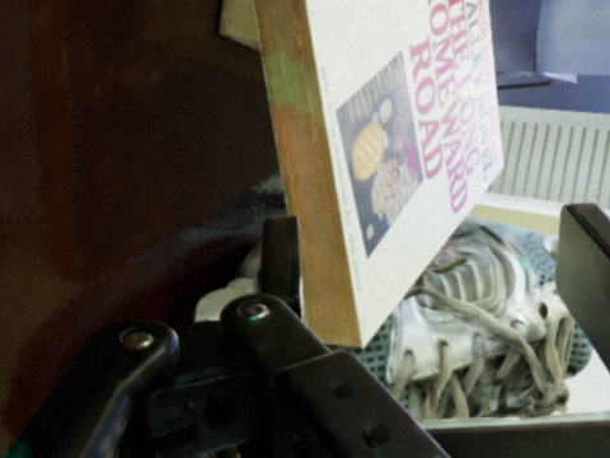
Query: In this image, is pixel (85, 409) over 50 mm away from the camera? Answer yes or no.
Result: yes
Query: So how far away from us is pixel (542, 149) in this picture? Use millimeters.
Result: 1961 mm from the camera.
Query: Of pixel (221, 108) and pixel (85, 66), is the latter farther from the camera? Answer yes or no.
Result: no
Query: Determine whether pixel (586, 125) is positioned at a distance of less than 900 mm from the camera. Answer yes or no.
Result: no
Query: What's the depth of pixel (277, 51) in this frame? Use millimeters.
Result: Its depth is about 200 mm.
